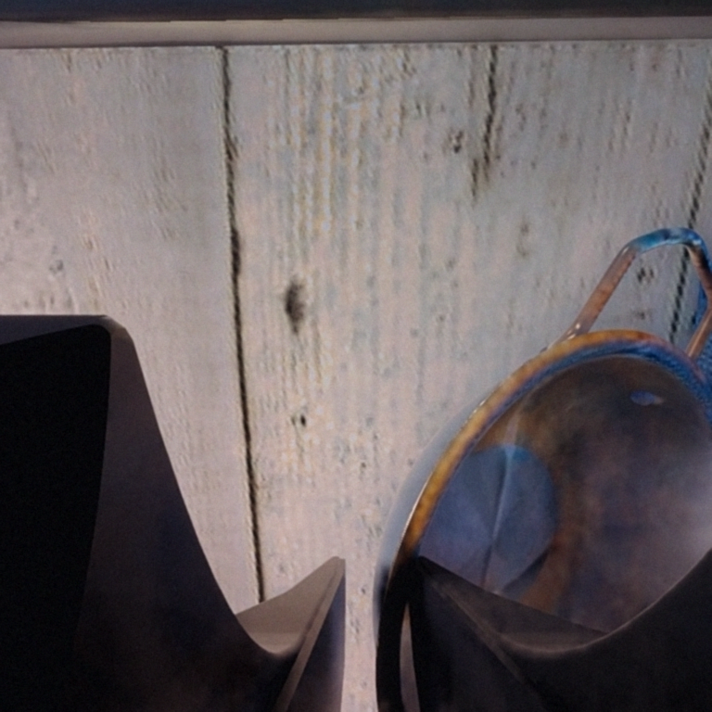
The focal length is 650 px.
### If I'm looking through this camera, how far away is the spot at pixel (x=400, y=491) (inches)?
Roughly 4.5 in

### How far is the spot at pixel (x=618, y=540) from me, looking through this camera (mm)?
Roughly 159 mm

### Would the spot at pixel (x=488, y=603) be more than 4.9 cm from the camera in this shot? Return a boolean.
True

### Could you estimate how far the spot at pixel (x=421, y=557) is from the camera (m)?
Roughly 0.118 m

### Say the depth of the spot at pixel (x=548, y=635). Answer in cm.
Roughly 6.1 cm

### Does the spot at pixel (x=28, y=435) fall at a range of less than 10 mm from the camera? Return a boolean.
False

